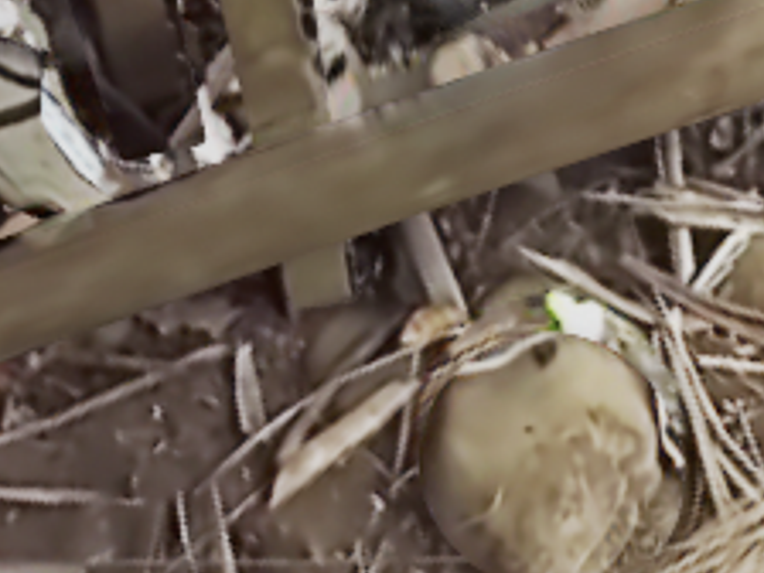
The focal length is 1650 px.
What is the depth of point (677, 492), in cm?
100.7
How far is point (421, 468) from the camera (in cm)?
102.9
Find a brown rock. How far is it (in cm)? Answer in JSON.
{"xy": [523, 468], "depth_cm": 98.5}
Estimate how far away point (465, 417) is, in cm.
102.0
